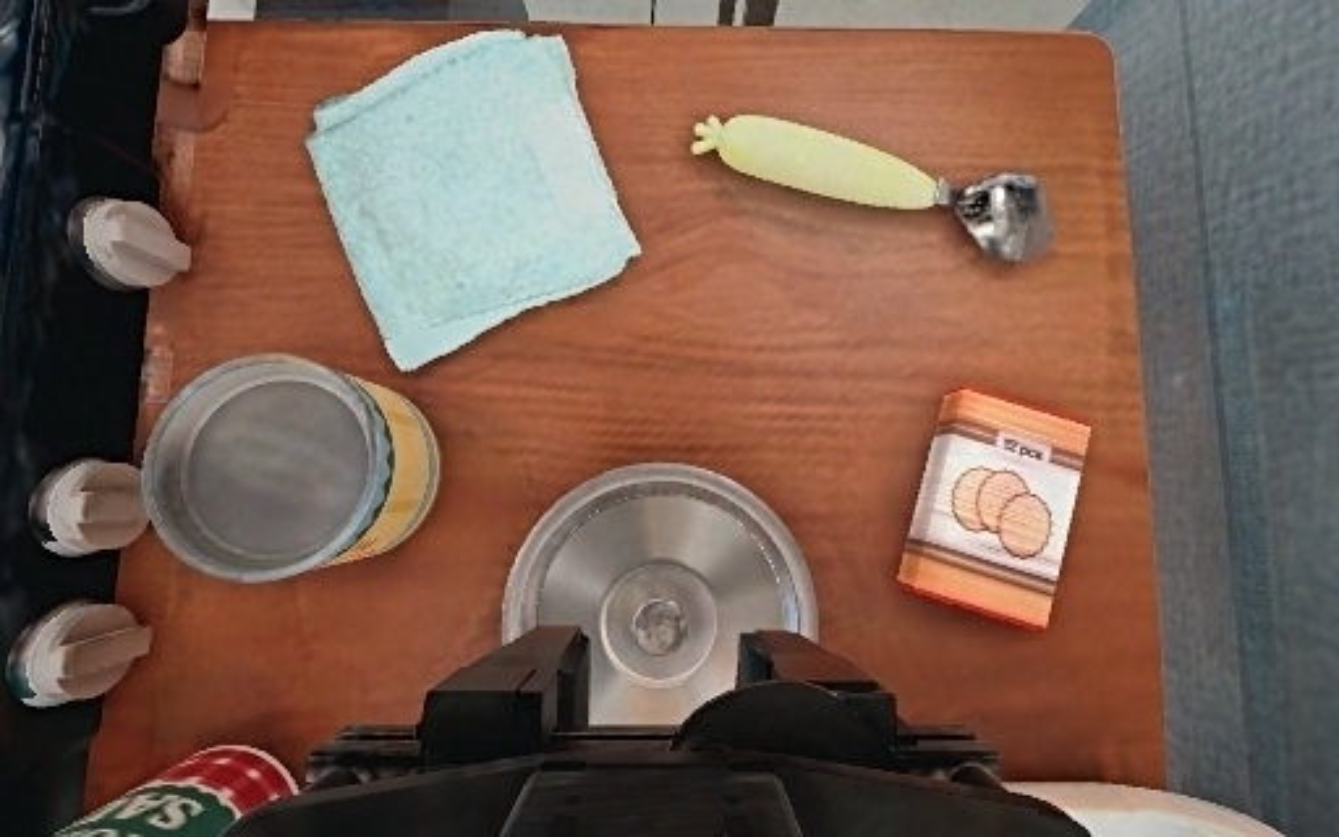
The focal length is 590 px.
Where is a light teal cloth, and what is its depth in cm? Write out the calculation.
Pixel: (443, 255)
Edges: (342, 241), (593, 141)
Size in pixels = √((593 - 342)² + (241 - 141)²) = 270 px
True size ≈ 10.5 cm
Distance = focal length · true size / size in pixels = 590 · 10.5 / 270 = 22.9 cm
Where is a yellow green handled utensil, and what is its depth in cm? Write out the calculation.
Pixel: (825, 160)
Edges: (693, 145), (1053, 225)
Size in pixels = √((1053 - 693)² + (225 - 145)²) = 369 px
True size ≈ 14.3 cm
Distance = focal length · true size / size in pixels = 590 · 14.3 / 369 = 22.9 cm
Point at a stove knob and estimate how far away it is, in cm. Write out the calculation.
Pixel: (158, 255)
Edges: (105, 269), (165, 219)
Size in pixels = √((165 - 105)² + (269 - 219)²) = 78 px
True size ≈ 2.9 cm
Distance = focal length · true size / size in pixels = 590 · 2.9 / 78 = 21.9 cm
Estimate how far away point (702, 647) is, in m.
0.18
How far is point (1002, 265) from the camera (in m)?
0.23
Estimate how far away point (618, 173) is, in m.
0.24
